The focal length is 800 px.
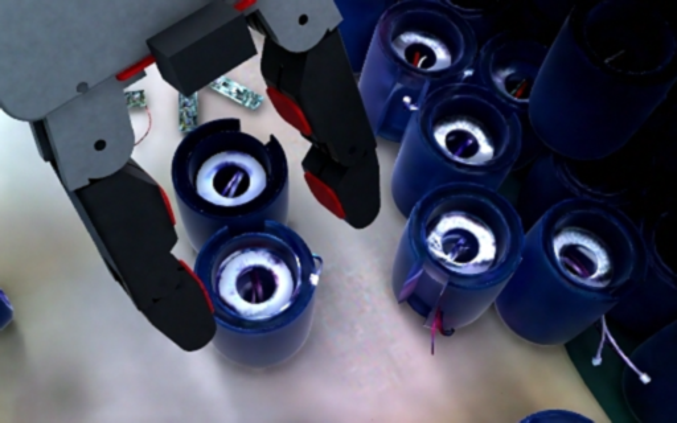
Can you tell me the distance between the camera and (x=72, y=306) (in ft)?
2.20

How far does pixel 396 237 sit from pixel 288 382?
16.1cm

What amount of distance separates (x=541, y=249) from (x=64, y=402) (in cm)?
39.3

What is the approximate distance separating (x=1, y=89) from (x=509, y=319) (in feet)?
1.52

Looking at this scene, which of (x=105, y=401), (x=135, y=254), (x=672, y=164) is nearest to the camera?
(x=135, y=254)

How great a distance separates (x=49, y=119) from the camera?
0.35m

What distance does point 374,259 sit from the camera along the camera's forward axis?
0.70m

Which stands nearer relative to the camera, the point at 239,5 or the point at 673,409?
the point at 239,5

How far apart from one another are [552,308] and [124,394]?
345mm

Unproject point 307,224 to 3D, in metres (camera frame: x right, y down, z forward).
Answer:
(-0.028, 0.011, 0.716)

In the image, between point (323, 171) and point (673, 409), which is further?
point (673, 409)

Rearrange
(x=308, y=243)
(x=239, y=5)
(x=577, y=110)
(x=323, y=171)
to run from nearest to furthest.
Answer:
(x=239, y=5) < (x=323, y=171) < (x=577, y=110) < (x=308, y=243)

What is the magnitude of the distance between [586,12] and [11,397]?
533mm

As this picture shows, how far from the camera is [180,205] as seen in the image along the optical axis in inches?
24.04

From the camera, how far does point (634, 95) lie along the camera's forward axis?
1.830ft

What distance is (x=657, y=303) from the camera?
2.099 feet

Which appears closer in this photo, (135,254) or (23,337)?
(135,254)

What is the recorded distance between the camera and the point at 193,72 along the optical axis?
356 mm

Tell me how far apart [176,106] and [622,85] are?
1.334ft

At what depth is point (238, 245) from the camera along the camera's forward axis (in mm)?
596

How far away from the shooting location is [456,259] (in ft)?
2.12

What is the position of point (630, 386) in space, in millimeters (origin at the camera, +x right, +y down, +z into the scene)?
(243, 146, 667)

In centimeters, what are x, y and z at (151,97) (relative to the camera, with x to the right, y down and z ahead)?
(-17.8, -10.9, 76.0)
